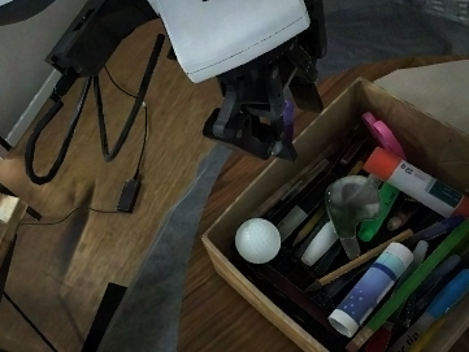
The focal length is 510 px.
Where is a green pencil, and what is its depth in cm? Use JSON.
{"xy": [454, 238], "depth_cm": 44.9}
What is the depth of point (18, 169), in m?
1.90
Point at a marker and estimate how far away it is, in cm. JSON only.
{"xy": [425, 321], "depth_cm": 43.4}
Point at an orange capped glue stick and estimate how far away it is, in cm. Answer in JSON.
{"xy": [444, 200], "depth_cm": 46.9}
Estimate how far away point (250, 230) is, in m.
0.47
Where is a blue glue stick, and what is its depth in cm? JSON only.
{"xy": [344, 312], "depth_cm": 42.4}
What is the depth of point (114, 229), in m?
1.67
